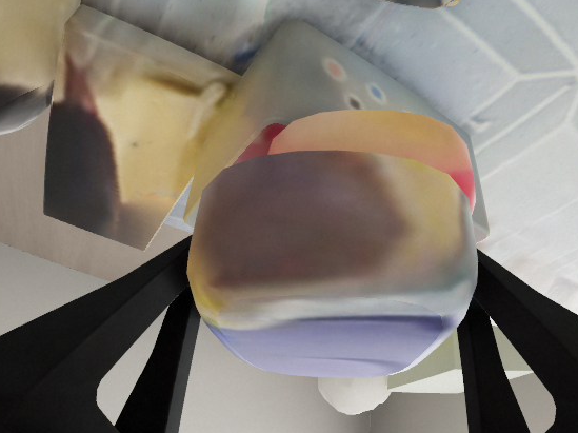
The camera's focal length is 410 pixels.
Say the depth of the flat carton at x=161, y=110. I need it in inches. Roughly is fine. Format: JSON Answer: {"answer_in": 8}
Determine the left-right offset of the flat carton at x=161, y=110 from the fingertips. I need it in inches. Roughly is fine. Format: JSON Positive means right. Answer: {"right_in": -4}
